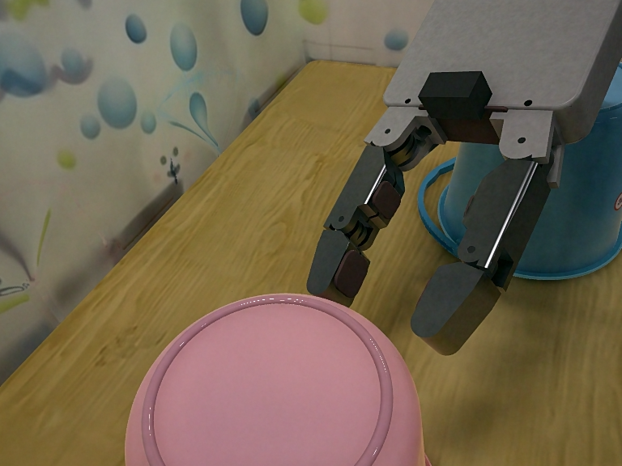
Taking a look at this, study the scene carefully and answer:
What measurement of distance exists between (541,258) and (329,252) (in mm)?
262

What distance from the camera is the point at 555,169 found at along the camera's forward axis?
339mm

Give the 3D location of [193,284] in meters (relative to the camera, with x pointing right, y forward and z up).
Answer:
(-0.130, 0.576, -0.057)

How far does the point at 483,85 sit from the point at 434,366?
0.253 meters

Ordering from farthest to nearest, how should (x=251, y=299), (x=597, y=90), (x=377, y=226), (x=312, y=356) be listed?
(x=377, y=226)
(x=597, y=90)
(x=251, y=299)
(x=312, y=356)

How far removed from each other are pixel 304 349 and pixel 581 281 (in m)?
0.366

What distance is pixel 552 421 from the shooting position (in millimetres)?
425

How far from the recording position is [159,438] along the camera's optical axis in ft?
0.854

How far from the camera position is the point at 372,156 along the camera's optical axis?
1.316ft

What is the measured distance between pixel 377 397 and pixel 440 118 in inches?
8.80

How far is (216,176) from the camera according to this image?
0.723 meters

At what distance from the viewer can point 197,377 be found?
28.5 cm

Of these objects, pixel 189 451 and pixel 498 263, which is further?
pixel 498 263

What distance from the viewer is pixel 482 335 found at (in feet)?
1.614

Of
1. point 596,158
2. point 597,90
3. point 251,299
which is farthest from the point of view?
point 596,158

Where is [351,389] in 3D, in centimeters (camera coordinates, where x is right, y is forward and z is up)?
(2.1, 27.1, -8.2)

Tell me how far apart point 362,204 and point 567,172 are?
0.211 meters

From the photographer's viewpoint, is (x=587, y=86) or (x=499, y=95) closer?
(x=587, y=86)

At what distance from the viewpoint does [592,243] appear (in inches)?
20.33

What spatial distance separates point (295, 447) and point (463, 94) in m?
0.243

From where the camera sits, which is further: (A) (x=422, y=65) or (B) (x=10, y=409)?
(B) (x=10, y=409)

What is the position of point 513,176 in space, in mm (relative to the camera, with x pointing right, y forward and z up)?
(125, 321, 35)

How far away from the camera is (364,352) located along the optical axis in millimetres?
286
